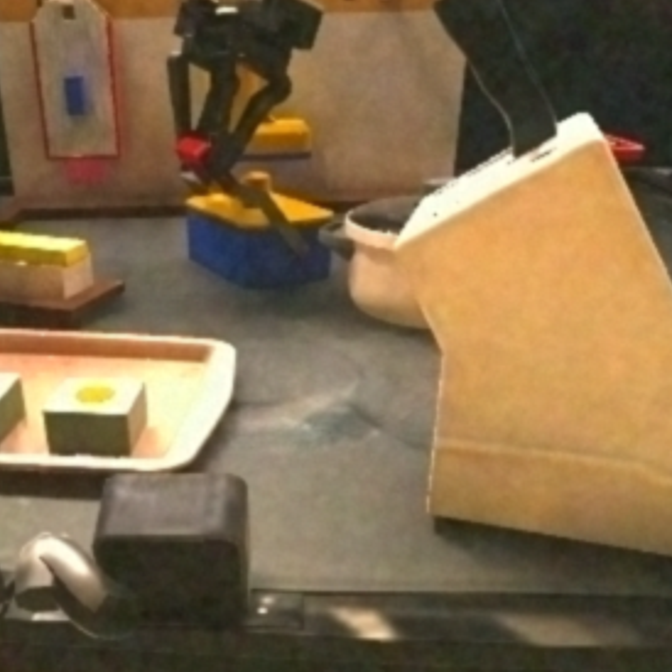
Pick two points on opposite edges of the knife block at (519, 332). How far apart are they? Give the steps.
True size ≈ 13.3 cm
Edges: (451, 187), (619, 546)
Size in pixels = √((619 − 451)² + (546 − 187)²) = 396 px
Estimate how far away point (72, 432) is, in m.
0.330
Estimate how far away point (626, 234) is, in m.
0.222
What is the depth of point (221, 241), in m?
0.572
